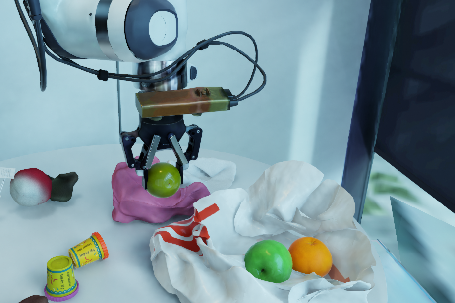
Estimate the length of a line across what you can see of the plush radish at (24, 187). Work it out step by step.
True size ≈ 7.5 cm
Opposite edges: (22, 169), (26, 206)
Size in pixels = √((26 - 22)² + (206 - 169)²) = 37 px
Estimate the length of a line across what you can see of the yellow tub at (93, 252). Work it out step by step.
True size ≈ 3.9 cm
Opposite edges: (80, 242), (91, 262)
Size in pixels = √((91 - 80)² + (262 - 242)²) = 23 px
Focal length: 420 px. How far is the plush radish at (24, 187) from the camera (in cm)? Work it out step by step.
Distance = focal length × true size / size in pixels = 420 × 7.5 / 37 = 85.1 cm
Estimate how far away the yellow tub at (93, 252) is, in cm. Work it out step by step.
Distance = focal length × true size / size in pixels = 420 × 3.9 / 23 = 71.2 cm
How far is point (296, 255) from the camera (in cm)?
68.7
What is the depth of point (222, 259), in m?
0.599
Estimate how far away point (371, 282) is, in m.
0.586
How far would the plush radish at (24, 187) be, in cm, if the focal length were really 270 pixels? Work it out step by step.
Distance = focal length × true size / size in pixels = 270 × 7.5 / 37 = 54.7 cm
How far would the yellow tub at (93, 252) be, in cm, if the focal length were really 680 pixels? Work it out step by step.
Distance = focal length × true size / size in pixels = 680 × 3.9 / 23 = 115.3 cm
